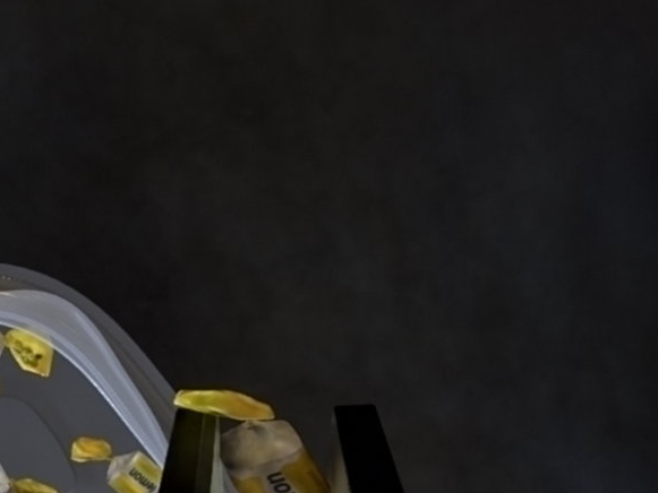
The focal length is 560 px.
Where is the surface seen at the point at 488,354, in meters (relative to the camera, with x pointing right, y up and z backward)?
(0.066, -0.045, -0.221)

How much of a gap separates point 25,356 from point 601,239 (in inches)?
8.96

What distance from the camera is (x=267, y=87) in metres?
0.17

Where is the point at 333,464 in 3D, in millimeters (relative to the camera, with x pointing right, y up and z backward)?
(1, -36, -87)

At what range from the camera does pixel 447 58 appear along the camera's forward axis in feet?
0.60

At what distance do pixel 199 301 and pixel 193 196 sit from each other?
3.6 cm

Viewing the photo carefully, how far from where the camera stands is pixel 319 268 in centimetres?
19.0

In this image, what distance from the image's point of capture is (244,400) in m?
0.08

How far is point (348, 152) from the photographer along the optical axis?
0.18 metres

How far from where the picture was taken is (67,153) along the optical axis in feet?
0.52

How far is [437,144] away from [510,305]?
7.5 cm

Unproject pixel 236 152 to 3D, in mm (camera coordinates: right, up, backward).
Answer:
(-29, 30, -171)

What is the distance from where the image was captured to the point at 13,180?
154 mm

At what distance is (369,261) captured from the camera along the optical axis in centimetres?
19.4

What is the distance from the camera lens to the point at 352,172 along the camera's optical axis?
0.18 m

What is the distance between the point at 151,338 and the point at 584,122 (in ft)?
0.60

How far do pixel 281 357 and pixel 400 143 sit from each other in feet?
0.28

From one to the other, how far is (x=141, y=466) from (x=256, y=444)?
0.395ft
